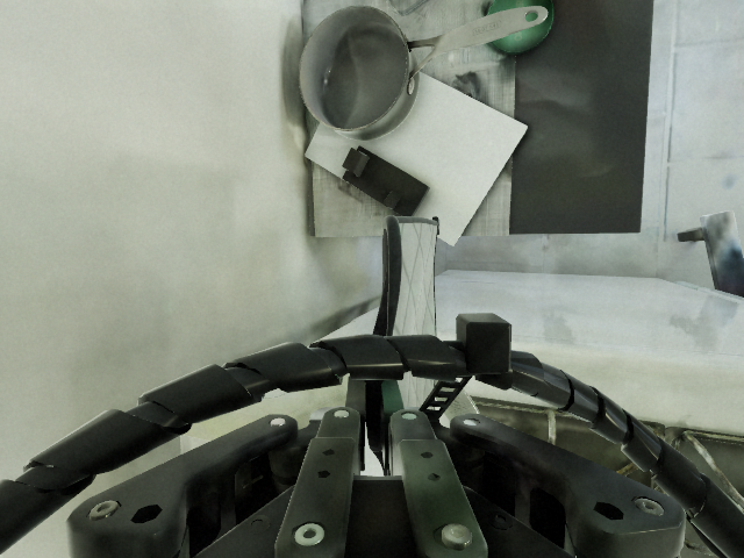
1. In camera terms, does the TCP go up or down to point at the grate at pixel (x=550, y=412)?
down
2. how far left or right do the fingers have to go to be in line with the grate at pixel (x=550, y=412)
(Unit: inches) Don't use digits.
right: eight inches
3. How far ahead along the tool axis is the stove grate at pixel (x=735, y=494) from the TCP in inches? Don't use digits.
eight inches
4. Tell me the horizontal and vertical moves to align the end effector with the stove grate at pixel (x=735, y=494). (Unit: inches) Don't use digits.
right: thirteen inches; down: seven inches
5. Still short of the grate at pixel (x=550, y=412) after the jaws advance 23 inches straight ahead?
nope
